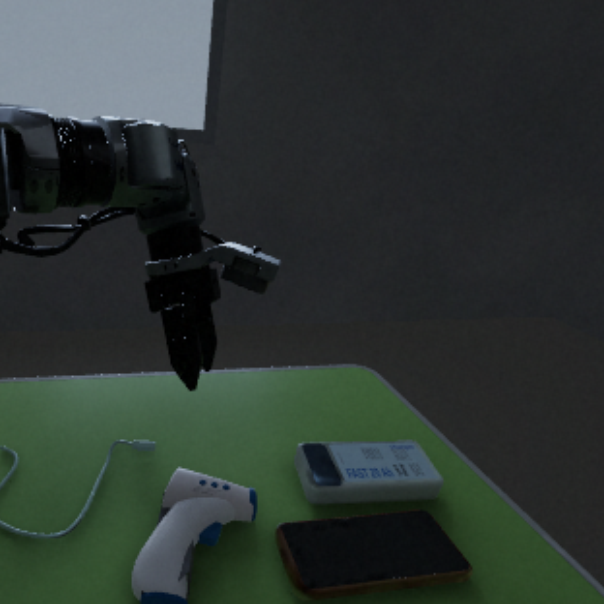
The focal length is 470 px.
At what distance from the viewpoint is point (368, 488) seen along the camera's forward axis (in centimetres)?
47.6

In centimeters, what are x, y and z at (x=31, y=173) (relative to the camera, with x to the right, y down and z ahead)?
(-17.2, -7.8, 28.7)

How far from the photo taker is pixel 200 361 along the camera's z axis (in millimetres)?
405

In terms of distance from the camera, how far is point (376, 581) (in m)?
0.383

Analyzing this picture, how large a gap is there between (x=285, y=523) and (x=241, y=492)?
0.050 m

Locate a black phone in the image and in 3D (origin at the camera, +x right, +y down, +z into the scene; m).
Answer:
(399,550), at (0.083, 0.229, 0.422)

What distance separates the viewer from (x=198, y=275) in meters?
0.416

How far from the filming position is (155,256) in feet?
1.358

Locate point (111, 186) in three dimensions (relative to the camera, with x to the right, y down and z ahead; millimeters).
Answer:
(-141, -78, 338)

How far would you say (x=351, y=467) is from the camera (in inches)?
19.48

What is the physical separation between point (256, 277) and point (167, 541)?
0.768 ft

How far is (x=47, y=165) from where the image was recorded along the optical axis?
0.293m

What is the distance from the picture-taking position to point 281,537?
0.403 metres
